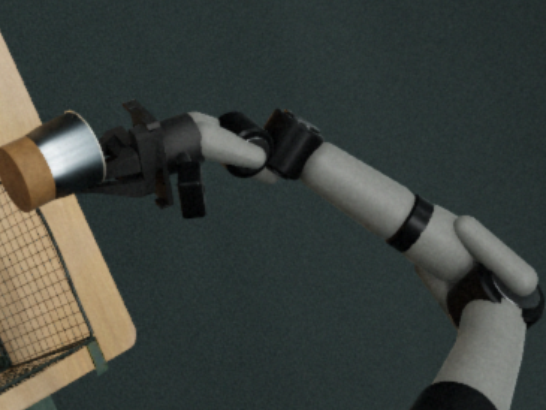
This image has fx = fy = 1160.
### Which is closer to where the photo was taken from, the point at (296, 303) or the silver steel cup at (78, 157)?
That would be the silver steel cup at (78, 157).

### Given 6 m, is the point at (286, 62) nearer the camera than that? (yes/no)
yes

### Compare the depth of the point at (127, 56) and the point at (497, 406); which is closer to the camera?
That's the point at (497, 406).

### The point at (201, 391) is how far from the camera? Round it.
It's 2.3 m away.

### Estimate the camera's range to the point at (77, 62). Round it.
Around 2.4 m.

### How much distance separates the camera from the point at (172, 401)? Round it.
The point at (172, 401) sits about 2.3 m away.

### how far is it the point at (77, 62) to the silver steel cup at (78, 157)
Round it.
It's about 1.3 m.

